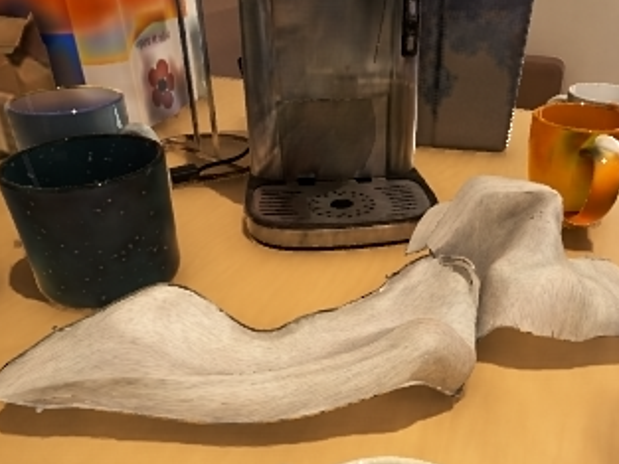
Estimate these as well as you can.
**Work out whether the point at (22,139) or the dark green mug at (115,241) is the more distant one.**
point at (22,139)

**In three-dimensional space, how far apart are the yellow-orange mug at (568,143) and the drip tray at (301,206)? Give it in millimetres.**
227

**Find the distance between the yellow-orange mug at (568,143) and the camera. Give it in millimetres.**
456

**What is the true 3D distance from the white towel at (175,338) to the dark green mug at (115,241)? Give it in millimetres.**
101

